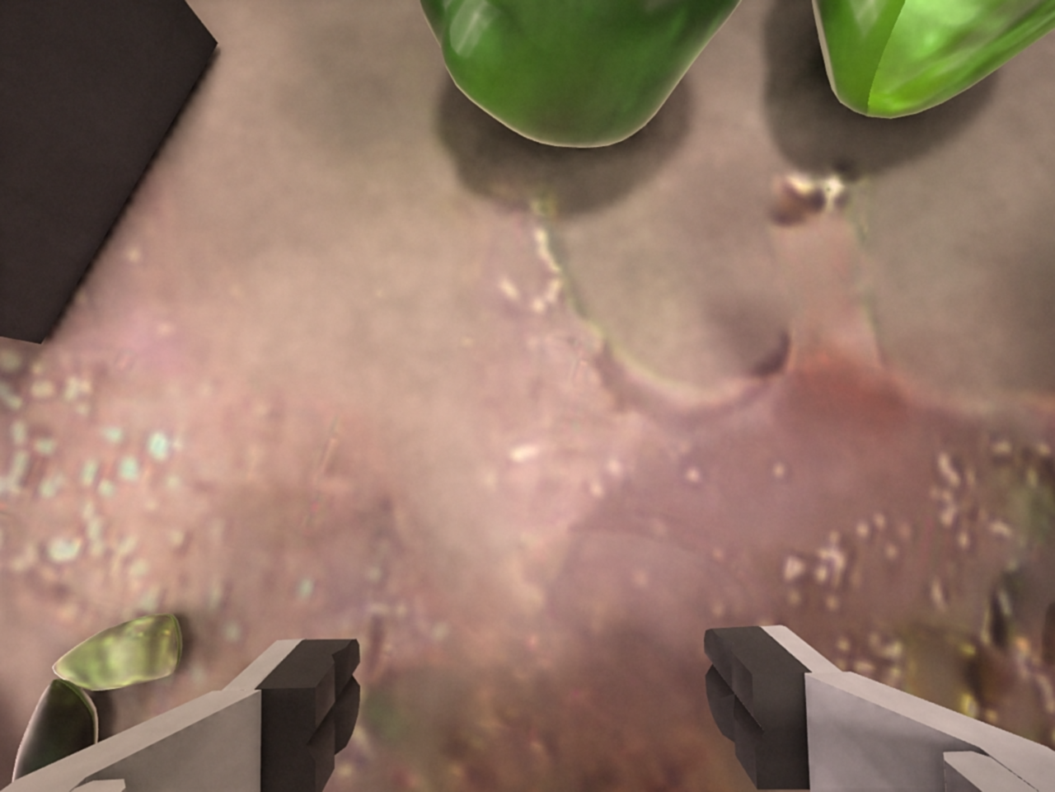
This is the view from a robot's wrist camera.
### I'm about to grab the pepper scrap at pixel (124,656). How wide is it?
2.1 cm

